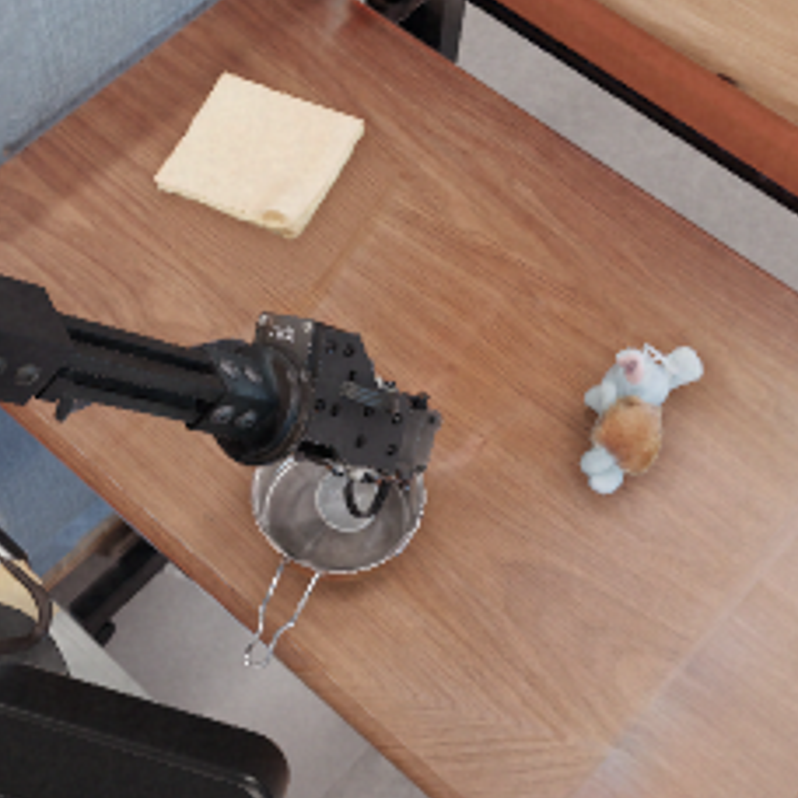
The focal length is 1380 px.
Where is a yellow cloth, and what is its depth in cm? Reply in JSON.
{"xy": [232, 148], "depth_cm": 92.0}
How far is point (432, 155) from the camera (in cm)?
92.2
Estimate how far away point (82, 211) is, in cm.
90.6
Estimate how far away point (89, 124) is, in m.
0.938
